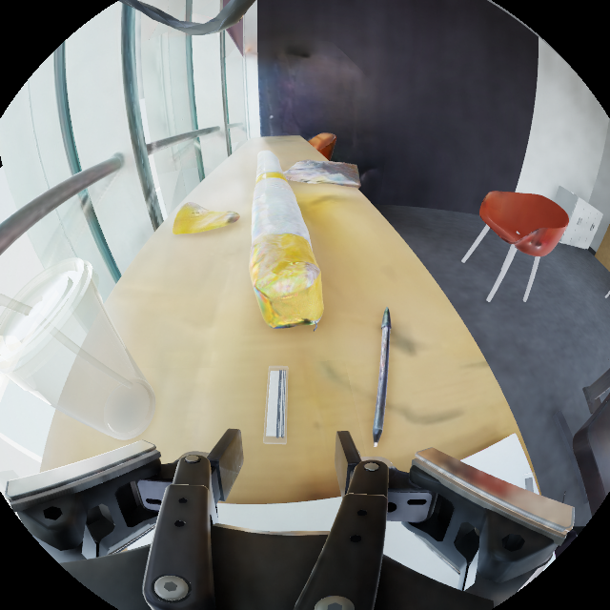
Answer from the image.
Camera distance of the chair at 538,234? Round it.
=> approximately 36 inches
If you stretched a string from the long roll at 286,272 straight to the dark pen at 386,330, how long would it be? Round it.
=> approximately 4 inches
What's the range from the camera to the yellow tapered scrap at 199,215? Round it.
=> approximately 16 inches
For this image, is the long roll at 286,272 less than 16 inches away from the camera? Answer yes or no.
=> yes
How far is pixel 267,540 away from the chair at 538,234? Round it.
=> approximately 66 inches
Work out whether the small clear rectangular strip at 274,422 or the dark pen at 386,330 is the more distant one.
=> the dark pen
